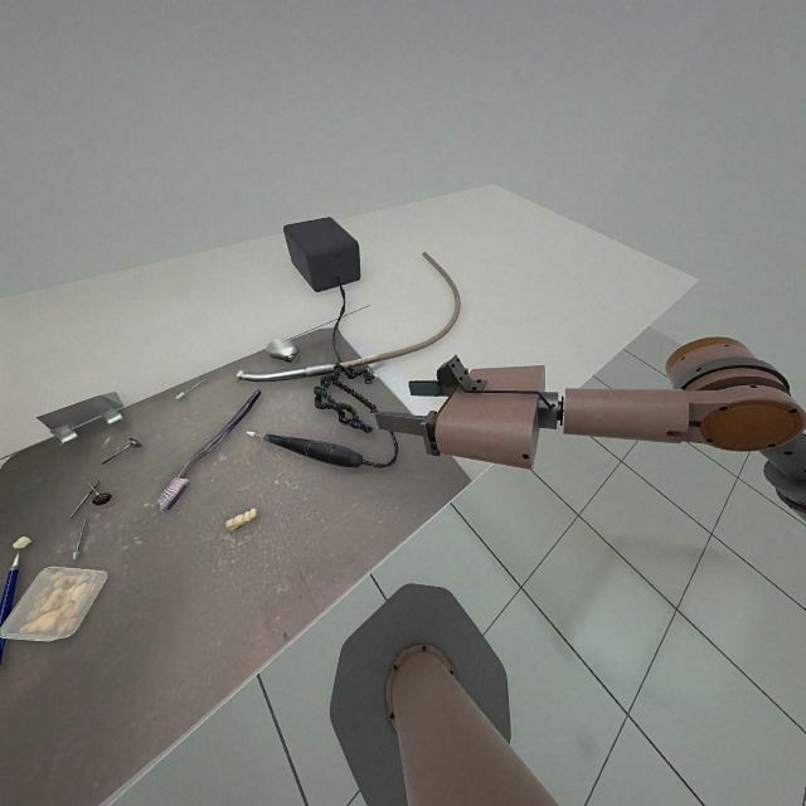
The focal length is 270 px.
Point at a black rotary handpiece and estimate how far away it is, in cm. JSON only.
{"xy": [296, 445], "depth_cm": 36.8}
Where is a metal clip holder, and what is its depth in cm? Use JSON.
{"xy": [69, 413], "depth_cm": 34.7}
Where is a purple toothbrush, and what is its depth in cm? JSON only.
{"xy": [170, 503], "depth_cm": 33.1}
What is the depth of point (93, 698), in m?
0.241
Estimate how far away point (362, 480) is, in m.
0.370
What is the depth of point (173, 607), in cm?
28.0
